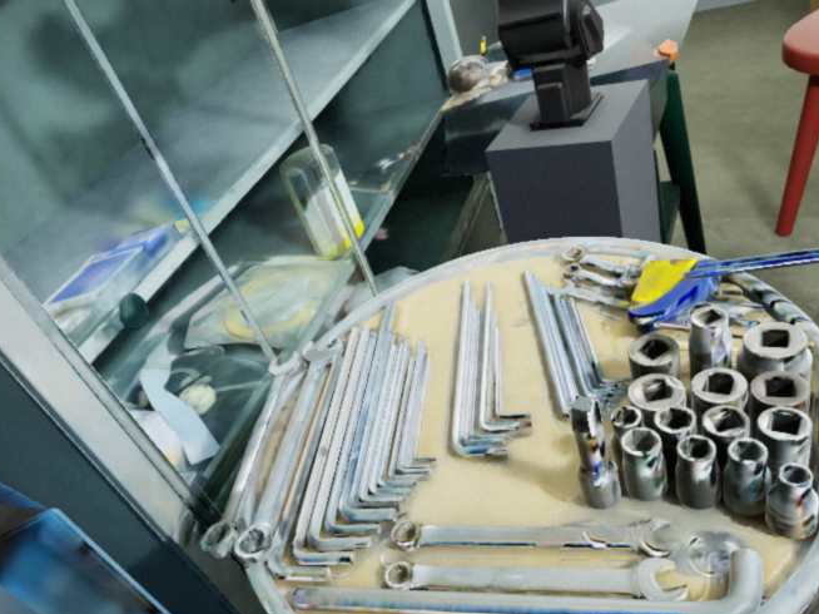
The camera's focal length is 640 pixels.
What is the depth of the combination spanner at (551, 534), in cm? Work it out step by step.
Physical span ≈ 14.6 cm
Edge pixels: (392, 530), (652, 537)
Span in the image = √((652 − 392)² + (537 − 530)²) = 260 px
Depth = focal length × physical span / span in the image = 640 × 14.6 / 260 = 35.9 cm
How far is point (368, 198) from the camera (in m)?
1.198
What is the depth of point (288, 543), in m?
0.423
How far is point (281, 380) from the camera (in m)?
0.542
